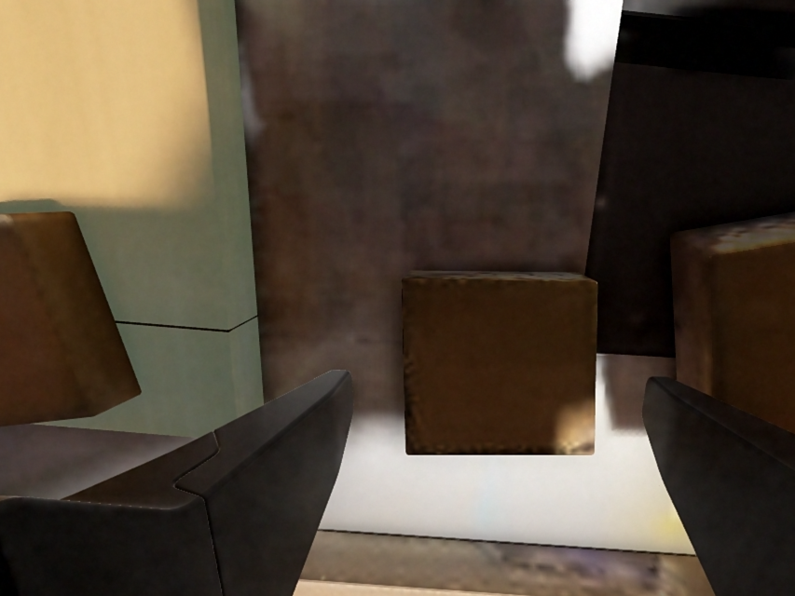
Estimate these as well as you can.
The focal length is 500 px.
Find the distance between the small wood block at pixel 523,375 and the camera. Use centimeters. Just the number. -> 11.5
Edge to edge, how wide is the small wood block at pixel 523,375 (centimeters)? Just the number. -> 4.4
